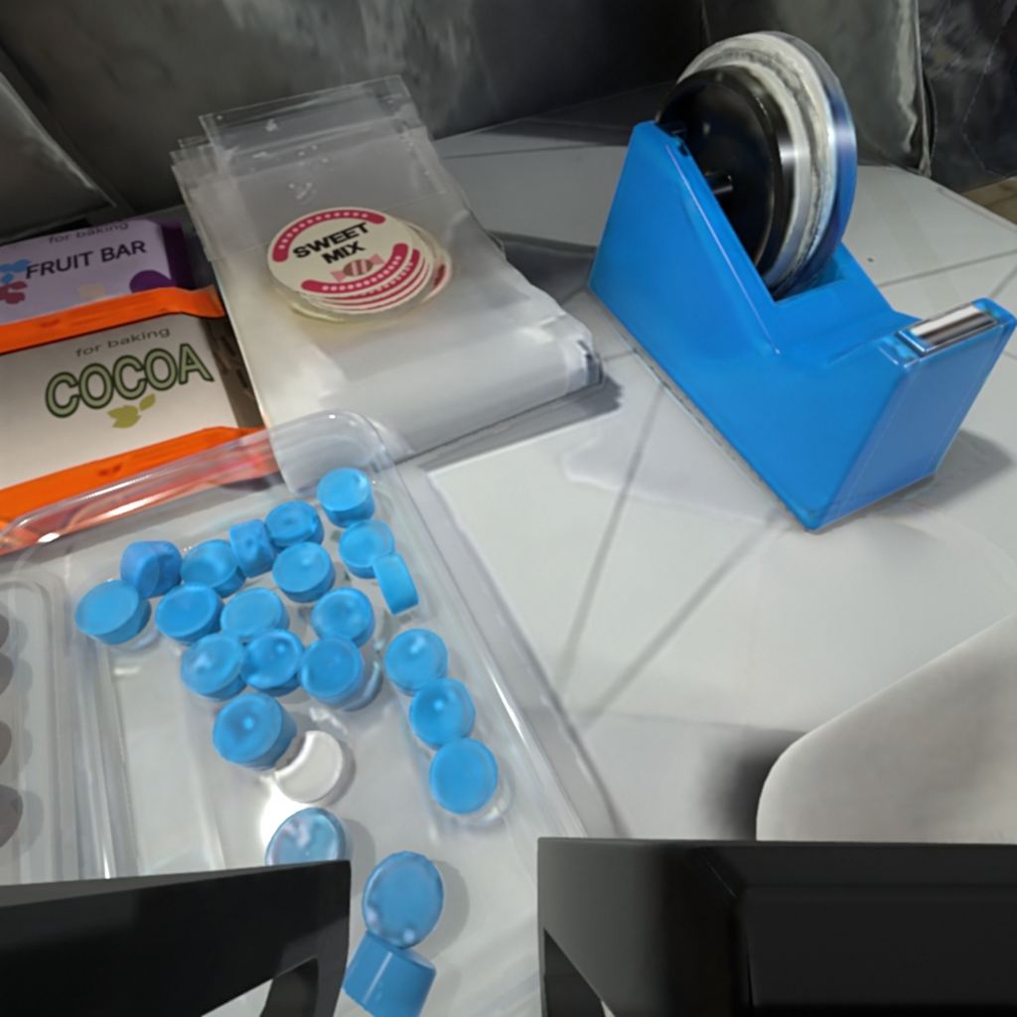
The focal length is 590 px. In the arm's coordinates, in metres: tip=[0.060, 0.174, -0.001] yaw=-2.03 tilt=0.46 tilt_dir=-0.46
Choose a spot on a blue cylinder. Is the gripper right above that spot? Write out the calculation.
Blue cylinder: pixel (472, 789)
Spot straight below the gripper: (471, 899)
Offset right in the image ≈ -0.001 m
Offset up in the image ≈ 0.024 m
Image right, in the arm's axes = (cos(yaw), sin(yaw)) = (cos(-2.03), sin(-2.03)) = (-0.443, -0.896)
Image up, in the arm's axes = (-sin(yaw), cos(yaw)) = (0.896, -0.443)
Move = offset right × image right + offset up × image up = -0.001 × (-0.443, -0.896) + 0.024 × (0.896, -0.443) = (0.022, -0.010) m
Goal = tip + move = (0.060, 0.174) + (0.022, -0.010) = (0.082, 0.164) m
Distance to move = √(0.022² + (-0.010)²) = 0.024 m
Lined up (within 0.02 m)? 0.024 ≥ 0.02, so no
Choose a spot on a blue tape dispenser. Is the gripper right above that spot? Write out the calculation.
Blue tape dispenser: pixel (668, 267)
Spot straight below the gripper: (471, 899)
Offset right in the image ≈ 0.073 m
Offset up in the image ≈ 0.211 m
Image right, in the arm's axes = (cos(yaw), sin(yaw)) = (cos(-2.03), sin(-2.03)) = (-0.443, -0.896)
Image up, in the arm's axes = (-sin(yaw), cos(yaw)) = (0.896, -0.443)
Move = offset right × image right + offset up × image up = 0.073 × (-0.443, -0.896) + 0.211 × (0.896, -0.443) = (0.157, -0.159) m
Goal = tip + move = (0.060, 0.174) + (0.157, -0.159) = (0.217, 0.015) m
Distance to move = √(0.157² + (-0.159)²) = 0.223 m
Lined up (within 0.02 m)? 0.223 ≥ 0.02, so no
